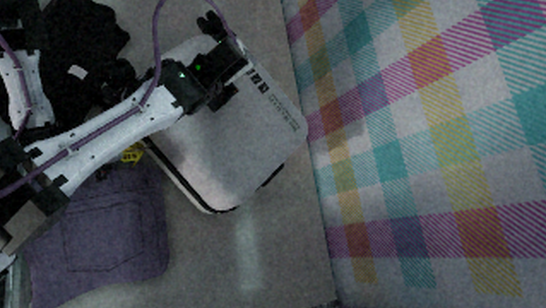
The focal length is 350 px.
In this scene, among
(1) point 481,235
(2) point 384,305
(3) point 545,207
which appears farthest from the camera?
(2) point 384,305

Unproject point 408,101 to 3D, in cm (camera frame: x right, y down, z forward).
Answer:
(30.9, -12.1, 76.6)

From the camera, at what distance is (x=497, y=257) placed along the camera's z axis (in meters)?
0.623

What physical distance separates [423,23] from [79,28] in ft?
2.658

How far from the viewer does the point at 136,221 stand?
31.76 inches

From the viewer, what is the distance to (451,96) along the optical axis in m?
0.672

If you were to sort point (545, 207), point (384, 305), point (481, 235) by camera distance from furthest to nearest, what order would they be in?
point (384, 305) → point (481, 235) → point (545, 207)

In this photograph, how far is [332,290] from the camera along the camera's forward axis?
1.016 metres

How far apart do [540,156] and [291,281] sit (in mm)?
656

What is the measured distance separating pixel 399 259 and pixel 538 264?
11.76 inches

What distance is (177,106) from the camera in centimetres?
48.3

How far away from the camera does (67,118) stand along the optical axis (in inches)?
31.24

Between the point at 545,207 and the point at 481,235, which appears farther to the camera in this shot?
the point at 481,235

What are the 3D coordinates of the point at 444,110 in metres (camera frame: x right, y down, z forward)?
(0.352, -0.091, 0.689)

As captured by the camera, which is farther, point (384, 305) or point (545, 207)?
point (384, 305)

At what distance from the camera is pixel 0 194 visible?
357 millimetres

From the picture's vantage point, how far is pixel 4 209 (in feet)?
1.304

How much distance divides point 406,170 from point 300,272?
415mm

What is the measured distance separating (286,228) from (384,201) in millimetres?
288

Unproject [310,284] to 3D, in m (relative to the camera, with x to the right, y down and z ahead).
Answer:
(0.109, 0.352, 0.989)

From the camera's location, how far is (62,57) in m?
0.817

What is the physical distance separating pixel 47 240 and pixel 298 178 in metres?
0.625
